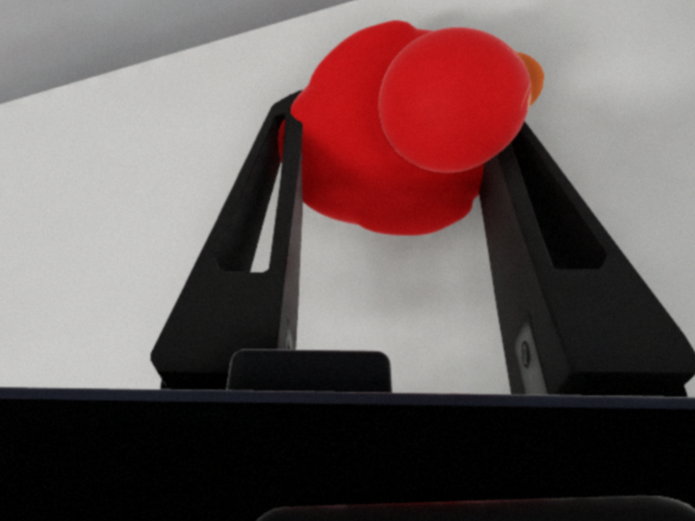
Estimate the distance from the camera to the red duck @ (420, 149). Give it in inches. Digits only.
3.7
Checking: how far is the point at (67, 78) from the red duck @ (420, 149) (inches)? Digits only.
5.3
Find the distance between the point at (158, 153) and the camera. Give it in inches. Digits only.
6.0
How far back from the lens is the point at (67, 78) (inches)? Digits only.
6.7
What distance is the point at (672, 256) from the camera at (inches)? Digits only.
6.0
